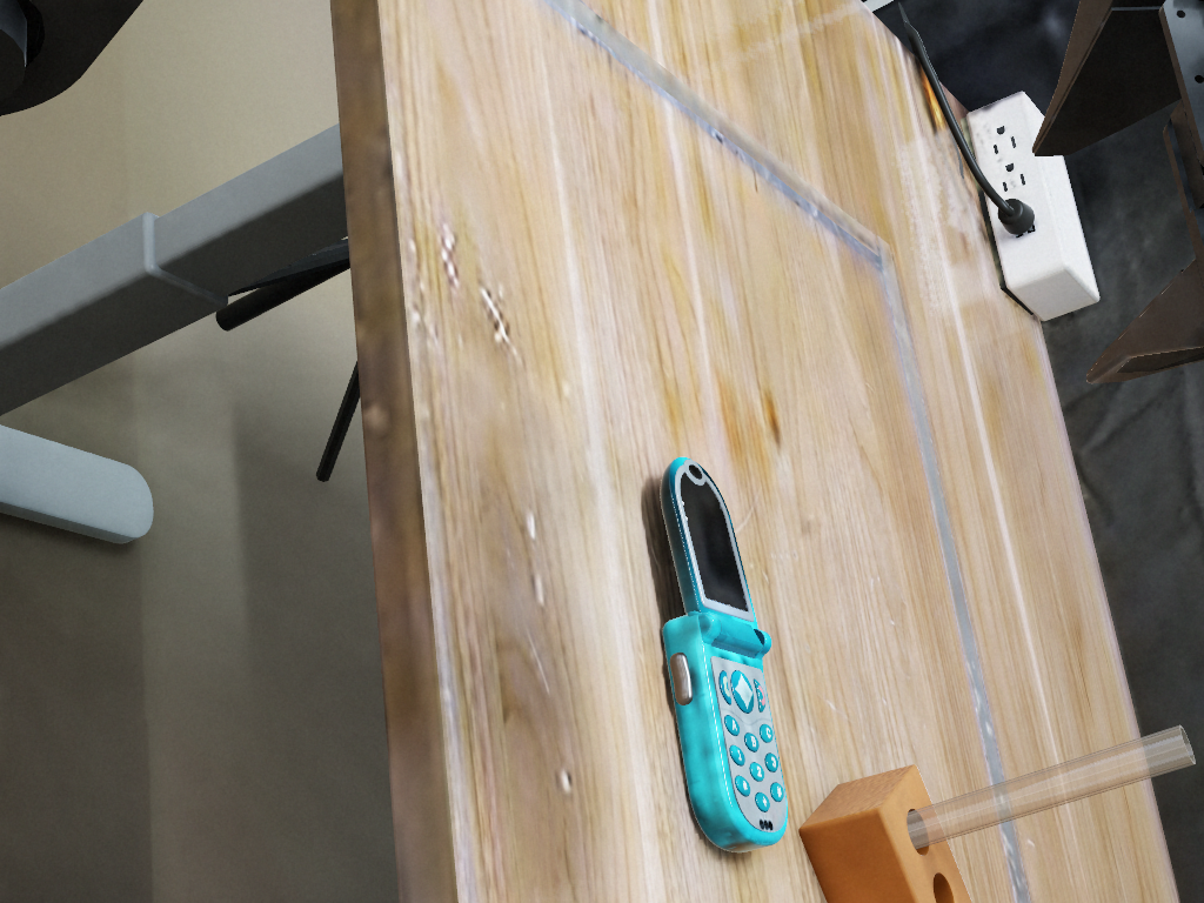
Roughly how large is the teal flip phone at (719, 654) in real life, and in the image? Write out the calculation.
Real size ~ 15.9 cm
Endpoints: (689, 458), (749, 851)
Apparent size = sqrt((749 - 689)**2 + (851 - 458)**2) = 398 px
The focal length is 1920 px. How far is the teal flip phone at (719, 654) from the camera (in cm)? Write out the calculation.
Distance = focal length * real size / apparent size = 1920 * 15.9 / 398 = 76.7 cm
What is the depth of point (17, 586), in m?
1.647
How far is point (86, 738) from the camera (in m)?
1.656
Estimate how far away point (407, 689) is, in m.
0.618
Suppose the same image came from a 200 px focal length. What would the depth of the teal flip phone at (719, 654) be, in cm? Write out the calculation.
Distance = focal length * real size / apparent size = 200 * 15.9 / 398 = 8.0 cm
